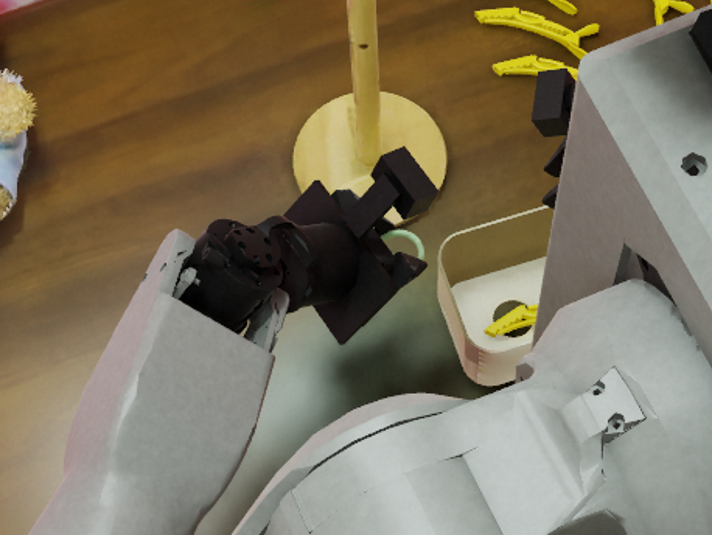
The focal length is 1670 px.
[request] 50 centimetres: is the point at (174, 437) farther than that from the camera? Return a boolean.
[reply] true
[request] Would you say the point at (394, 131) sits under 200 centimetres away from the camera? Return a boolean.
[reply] true
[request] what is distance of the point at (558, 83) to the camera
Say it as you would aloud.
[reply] one hundred twenty-one centimetres
